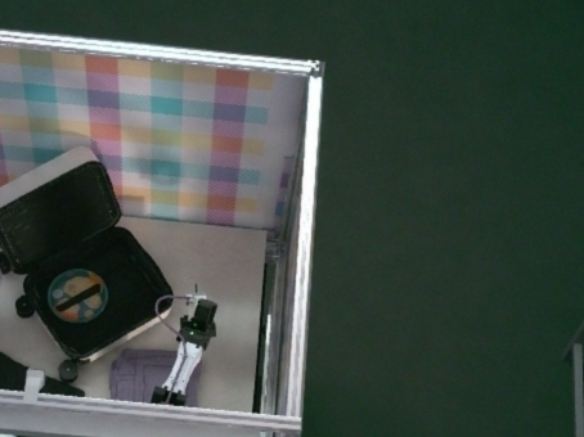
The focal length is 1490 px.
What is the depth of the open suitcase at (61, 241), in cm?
435.5
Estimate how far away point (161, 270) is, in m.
4.612
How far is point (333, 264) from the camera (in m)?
5.519
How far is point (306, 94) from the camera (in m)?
3.971
